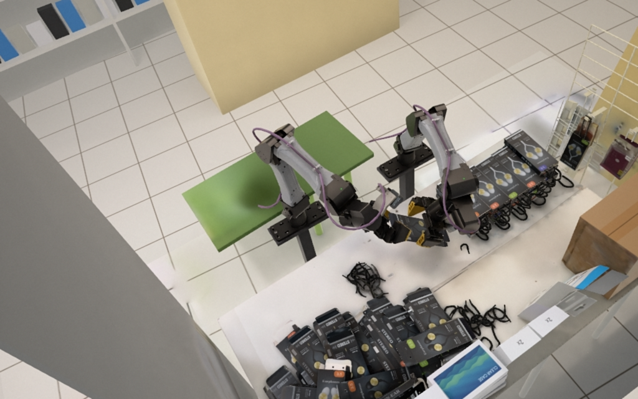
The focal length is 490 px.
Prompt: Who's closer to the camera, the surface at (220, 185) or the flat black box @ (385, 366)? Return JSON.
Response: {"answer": "flat black box @ (385, 366)"}

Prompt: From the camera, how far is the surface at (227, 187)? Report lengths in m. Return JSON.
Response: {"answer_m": 2.07}

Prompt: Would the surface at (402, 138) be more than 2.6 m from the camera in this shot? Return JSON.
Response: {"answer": false}

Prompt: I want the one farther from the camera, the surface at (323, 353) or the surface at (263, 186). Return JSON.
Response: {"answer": "surface at (263, 186)"}

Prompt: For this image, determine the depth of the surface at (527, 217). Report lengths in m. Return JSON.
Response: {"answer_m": 1.55}

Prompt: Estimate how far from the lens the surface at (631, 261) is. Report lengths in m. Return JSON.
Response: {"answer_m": 1.22}

